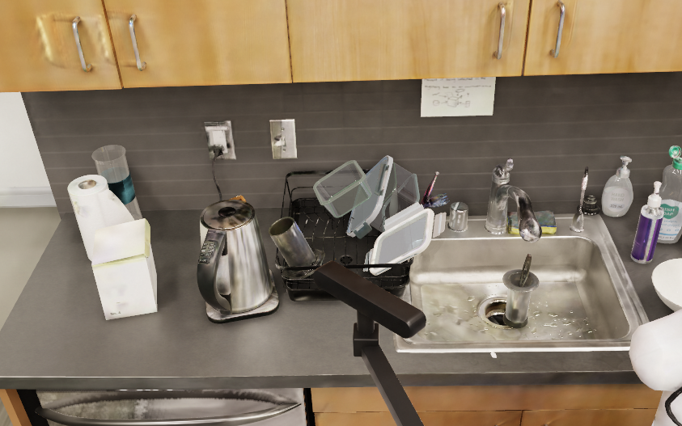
Query: how far between point 226,111 and point 306,5
In meters, please. Just the number.
Result: 0.53
Query: Do you think the clear container at 340,189 or point 262,27 is closer to the camera?
Result: point 262,27
Query: What depth does the camera see the metal cylinder at 283,240 at (meters)? Just the number.
Result: 1.63
Query: How far does the camera sit from the electric kettle at 228,248 (meters)? Just the number.
Result: 1.58
